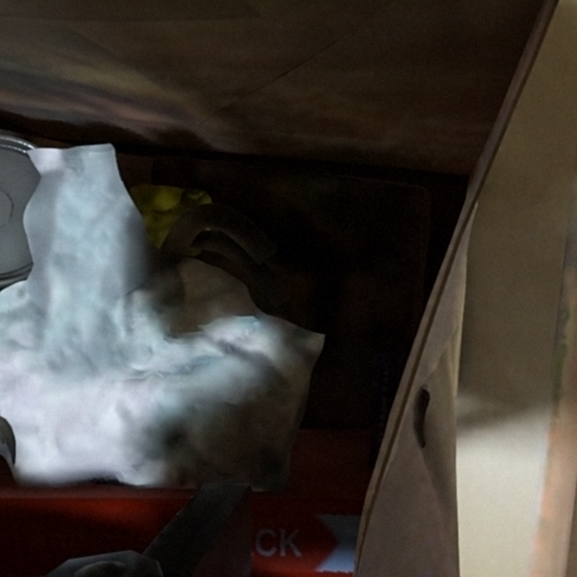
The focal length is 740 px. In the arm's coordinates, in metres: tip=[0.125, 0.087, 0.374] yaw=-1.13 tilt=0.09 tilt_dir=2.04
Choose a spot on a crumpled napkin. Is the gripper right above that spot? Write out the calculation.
Crumpled napkin: at (132, 323)
Spot straight below the gripper: (451, 344)
Offset right in the image ≈ -0.107 m
Offset up in the image ≈ 0.024 m
Image right, in the arm's axes = (cos(yaw), sin(yaw)) = (cos(-1.13), sin(-1.13)) = (0.427, -0.904)
Image up, in the arm's axes = (-sin(yaw), cos(yaw)) = (0.904, 0.427)
Move = offset right * image right + offset up * image up = -0.107 * (0.427, -0.904) + 0.024 * (0.904, 0.427) = (-0.024, 0.107) m
Target = tip + move = (0.125, 0.087) + (-0.024, 0.107) = (0.101, 0.194) m
Length of the move = sqrt((-0.024)^2 + 0.107^2) = 0.110 m
Lined up (within 0.02 m)? 0.110 >= 0.02, so no
